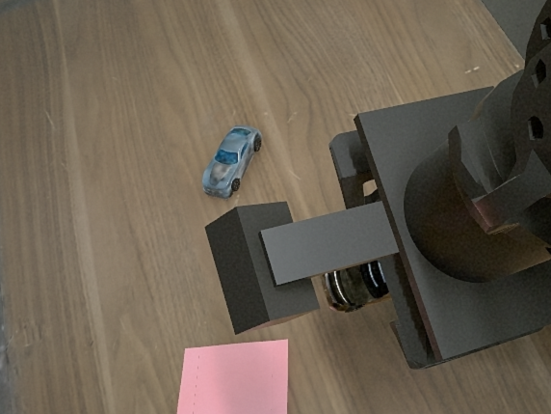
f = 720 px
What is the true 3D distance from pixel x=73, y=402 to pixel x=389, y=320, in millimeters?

230 millimeters

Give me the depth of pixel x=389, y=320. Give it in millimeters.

498 millimeters

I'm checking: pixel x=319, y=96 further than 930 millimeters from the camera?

no

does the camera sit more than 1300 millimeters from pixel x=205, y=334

no

